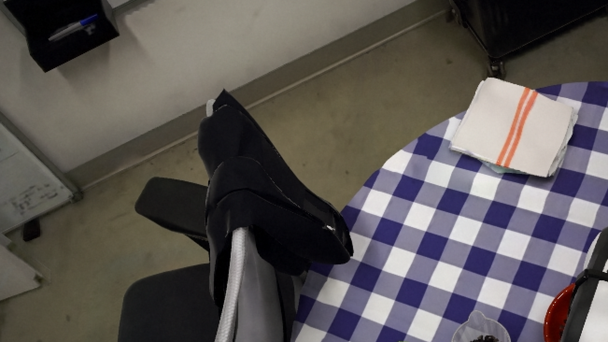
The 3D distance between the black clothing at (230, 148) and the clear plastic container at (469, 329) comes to 0.43 metres.
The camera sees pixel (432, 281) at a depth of 1.36 metres.
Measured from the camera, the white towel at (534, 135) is 1.40 metres away.
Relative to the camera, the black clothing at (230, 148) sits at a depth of 1.14 metres.
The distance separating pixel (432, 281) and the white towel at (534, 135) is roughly 0.29 metres.
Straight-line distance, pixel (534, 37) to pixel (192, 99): 0.99 metres.
